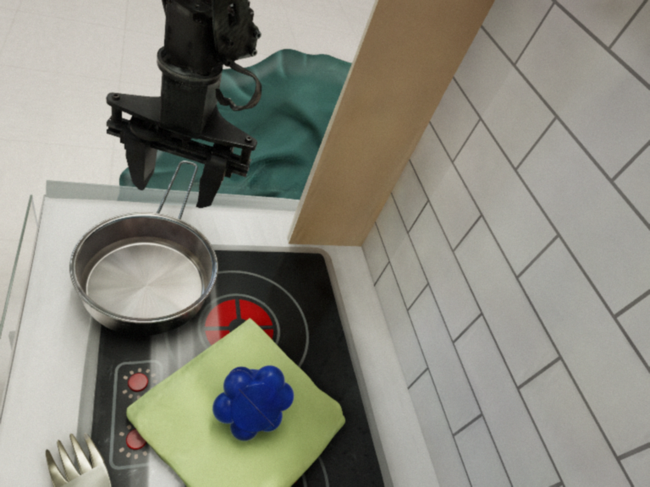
**How far into the scene is the blue bumpy ball at [263, 397], counting from the camera, in millimetres?**
285 millimetres

**So how far away from us is the silver pot at [156, 291] in this picture, in millimetres?**
355 millimetres

**Checking: how far is the point at [38, 413] from my camera right now, in millimetres?**
284 millimetres

**Estimate the distance from the camera to the point at [246, 328]. (Unit: millimetres)**
349 millimetres

**How far off is the blue bumpy ball at [263, 397] from the silver pot at [156, 291], in millimetres?**
127 millimetres

**Work out which of the point at [47, 464] and the point at [140, 340] is closer to the camera.**
the point at [47, 464]

**How far do you reckon the point at [553, 324] is from the point at [246, 328], in millimetres?**
205 millimetres

**which one is more distant the point at [553, 324] or the point at [452, 343]**
the point at [452, 343]

